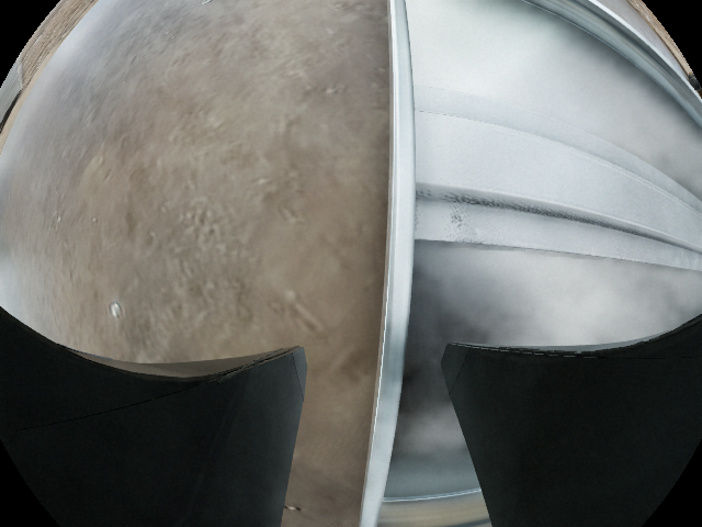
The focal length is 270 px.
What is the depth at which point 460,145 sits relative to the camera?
0.109 meters

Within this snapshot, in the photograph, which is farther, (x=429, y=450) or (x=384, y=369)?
(x=429, y=450)

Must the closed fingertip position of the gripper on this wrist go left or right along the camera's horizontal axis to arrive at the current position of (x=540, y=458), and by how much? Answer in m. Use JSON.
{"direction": "right", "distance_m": 0.028}

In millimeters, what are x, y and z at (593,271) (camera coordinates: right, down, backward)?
(146, 5, -116)

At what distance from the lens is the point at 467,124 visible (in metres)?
0.109

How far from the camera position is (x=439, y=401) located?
0.117 metres

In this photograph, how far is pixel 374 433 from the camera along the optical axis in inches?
3.09

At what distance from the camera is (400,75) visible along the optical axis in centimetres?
8.1

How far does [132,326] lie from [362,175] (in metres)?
0.160

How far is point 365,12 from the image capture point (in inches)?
4.88

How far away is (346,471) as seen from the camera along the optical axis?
0.119 metres

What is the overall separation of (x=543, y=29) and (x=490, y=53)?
88 mm

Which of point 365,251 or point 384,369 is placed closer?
point 384,369

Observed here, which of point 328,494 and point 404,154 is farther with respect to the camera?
point 328,494

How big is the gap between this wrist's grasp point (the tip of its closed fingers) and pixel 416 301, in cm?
3.8

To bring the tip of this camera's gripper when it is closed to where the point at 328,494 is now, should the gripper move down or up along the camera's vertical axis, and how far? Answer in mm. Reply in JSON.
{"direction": "down", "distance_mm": 110}

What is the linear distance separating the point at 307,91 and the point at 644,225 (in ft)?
0.771

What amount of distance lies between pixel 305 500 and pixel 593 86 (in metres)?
0.360

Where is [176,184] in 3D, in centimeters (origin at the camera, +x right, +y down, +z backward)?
(-9.7, -4.4, -12.4)

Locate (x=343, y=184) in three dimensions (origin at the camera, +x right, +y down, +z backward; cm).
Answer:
(-0.3, -3.6, -12.2)

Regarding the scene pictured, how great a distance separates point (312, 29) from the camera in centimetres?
12.5

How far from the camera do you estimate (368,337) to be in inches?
4.73

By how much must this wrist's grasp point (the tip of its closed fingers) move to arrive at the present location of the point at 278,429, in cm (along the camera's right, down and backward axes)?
(-2.6, 1.3, 3.4)

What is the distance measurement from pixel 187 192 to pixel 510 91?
195 millimetres
